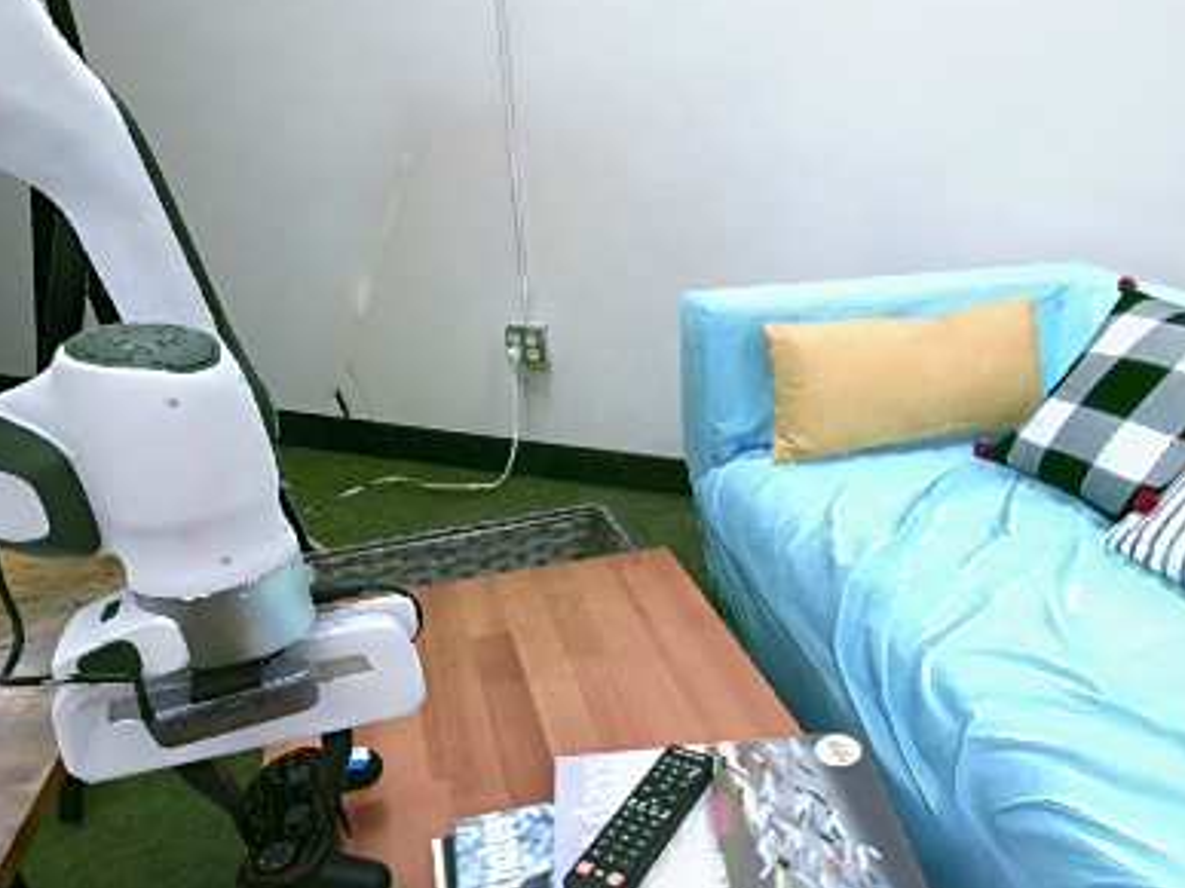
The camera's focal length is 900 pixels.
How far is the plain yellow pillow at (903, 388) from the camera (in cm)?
146.8
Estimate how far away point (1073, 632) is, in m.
1.008
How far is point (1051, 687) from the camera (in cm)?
92.3
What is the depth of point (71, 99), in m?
0.464
